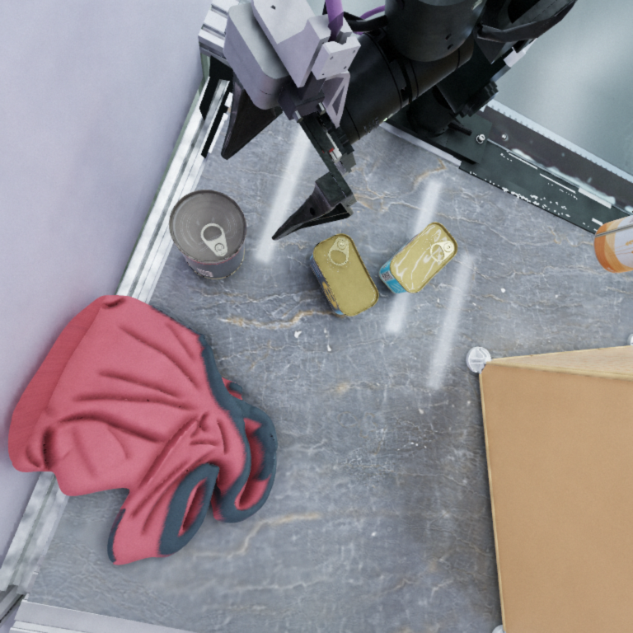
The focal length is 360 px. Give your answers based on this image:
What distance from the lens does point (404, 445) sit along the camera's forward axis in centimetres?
49.4

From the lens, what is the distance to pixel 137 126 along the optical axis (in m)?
0.38

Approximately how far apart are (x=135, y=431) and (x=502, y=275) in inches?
21.25

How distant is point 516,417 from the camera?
1.482 feet

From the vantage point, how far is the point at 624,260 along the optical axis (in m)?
0.41

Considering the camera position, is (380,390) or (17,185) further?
(380,390)

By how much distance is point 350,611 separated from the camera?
0.47 metres

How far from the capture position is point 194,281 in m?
0.44

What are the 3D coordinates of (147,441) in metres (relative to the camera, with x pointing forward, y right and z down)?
(0.390, -0.186, 0.137)

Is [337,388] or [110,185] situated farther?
[337,388]

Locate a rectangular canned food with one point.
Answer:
(429, 242)

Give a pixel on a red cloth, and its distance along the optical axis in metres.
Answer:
(147, 426), 0.385 metres

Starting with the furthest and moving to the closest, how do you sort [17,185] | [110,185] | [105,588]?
[105,588]
[110,185]
[17,185]

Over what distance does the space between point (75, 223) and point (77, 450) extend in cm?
22.9

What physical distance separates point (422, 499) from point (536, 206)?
1.571 feet

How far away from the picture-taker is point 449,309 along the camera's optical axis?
1.707ft

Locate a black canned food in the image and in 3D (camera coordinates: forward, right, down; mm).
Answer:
(218,236), at (356, -98, -80)

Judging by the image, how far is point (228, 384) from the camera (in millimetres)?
436

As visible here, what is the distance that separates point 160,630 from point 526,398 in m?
0.52

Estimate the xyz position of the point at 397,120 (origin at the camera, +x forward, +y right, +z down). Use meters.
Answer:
(0.504, 0.115, -0.278)
